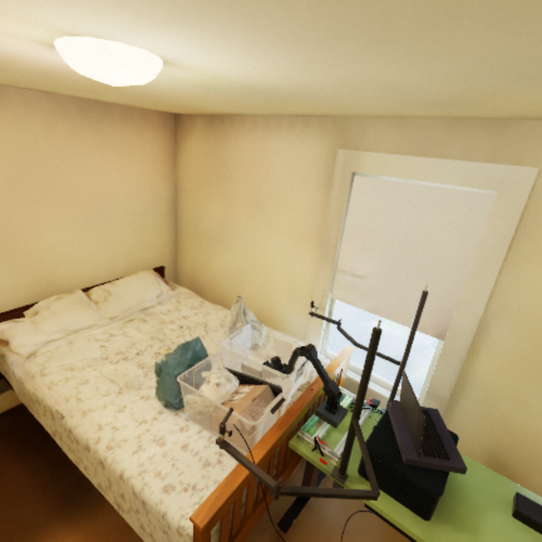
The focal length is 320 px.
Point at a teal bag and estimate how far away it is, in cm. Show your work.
Location: (197, 353)
Endpoints: (160, 403), (191, 338)
Size in pixels = √((191 - 160)² + (403 - 338)²) = 72 px
Actual size ≈ 39.6 cm
Distance from the camera = focal length · actual size / size in pixels = 320 · 39.6 / 72 = 176.0 cm
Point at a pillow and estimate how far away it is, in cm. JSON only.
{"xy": [121, 297], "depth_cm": 268.0}
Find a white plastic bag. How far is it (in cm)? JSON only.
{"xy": [213, 385], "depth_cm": 175.1}
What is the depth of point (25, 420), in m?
2.573
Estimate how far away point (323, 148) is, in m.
2.251
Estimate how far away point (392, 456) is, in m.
1.480
